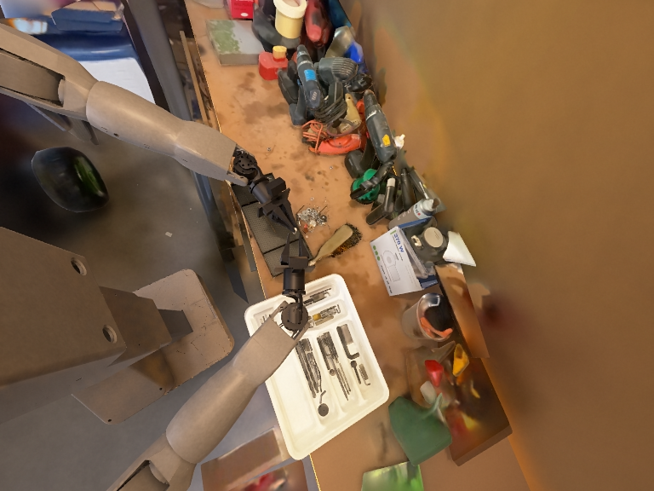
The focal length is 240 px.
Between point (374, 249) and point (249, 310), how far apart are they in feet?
1.588

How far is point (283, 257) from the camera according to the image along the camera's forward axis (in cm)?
60.4

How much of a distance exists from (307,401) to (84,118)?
857mm

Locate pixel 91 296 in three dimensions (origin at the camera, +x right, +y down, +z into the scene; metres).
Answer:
(-0.367, 0.079, 0.368)

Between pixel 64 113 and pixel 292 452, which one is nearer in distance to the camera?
pixel 64 113

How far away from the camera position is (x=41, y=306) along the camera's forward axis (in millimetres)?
268

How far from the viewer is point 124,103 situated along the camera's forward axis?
0.485 m

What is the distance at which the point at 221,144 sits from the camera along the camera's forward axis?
0.589 metres

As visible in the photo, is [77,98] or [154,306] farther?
[154,306]

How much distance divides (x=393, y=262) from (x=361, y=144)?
0.498m

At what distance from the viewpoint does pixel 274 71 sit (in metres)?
0.947

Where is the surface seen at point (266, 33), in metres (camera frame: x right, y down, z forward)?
(-0.245, -0.852, 0.950)

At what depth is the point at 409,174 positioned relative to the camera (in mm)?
807

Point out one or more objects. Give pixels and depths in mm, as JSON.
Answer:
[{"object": "translucent bucket", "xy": [431, 306], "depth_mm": 776}, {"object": "white organizer", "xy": [295, 430], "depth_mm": 659}, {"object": "white pump box", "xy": [400, 267], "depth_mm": 765}, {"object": "blue-grey cordless drill", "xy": [310, 78], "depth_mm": 786}]

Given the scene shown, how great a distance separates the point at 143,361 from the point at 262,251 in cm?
72.7

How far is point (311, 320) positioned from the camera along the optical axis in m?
0.755

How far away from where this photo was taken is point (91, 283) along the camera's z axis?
386 mm

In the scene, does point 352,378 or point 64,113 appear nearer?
point 64,113
